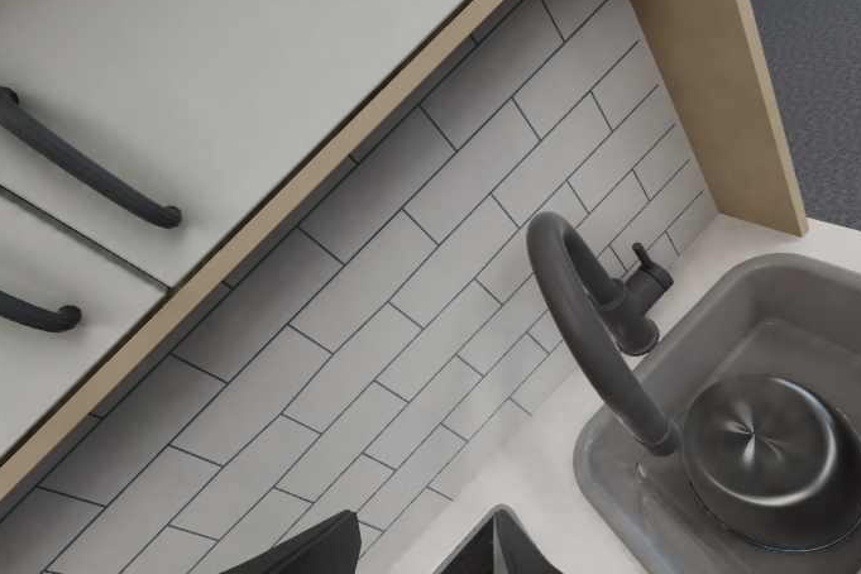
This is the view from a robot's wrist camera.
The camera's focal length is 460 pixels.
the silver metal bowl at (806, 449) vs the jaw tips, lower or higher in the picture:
Higher.
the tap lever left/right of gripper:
Right.
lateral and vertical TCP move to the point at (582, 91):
Right by 8.1 cm, up by 7.0 cm.
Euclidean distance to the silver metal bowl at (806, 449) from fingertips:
29.0 cm.
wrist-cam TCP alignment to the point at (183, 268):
Left by 10.9 cm, up by 1.6 cm.
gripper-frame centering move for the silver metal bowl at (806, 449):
Right by 21.6 cm, down by 13.0 cm.
